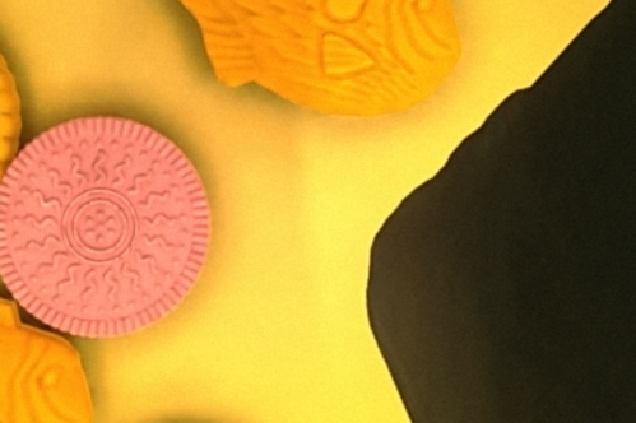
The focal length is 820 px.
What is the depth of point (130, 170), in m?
0.17
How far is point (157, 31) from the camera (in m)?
0.18
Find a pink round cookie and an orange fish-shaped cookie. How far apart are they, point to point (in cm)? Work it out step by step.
Pink round cookie: pixel (110, 240), depth ≈ 16.6 cm
Orange fish-shaped cookie: pixel (323, 41), depth ≈ 16.1 cm
Offset in the image plane ≈ 5.8 cm
Depth offset = 16.6 - 16.1 = 0.5 cm
Total distance = √(offset in the image plane² + depth offset²) = √(5.8² + 0.5²) = 5.8 cm
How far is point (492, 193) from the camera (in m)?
0.06
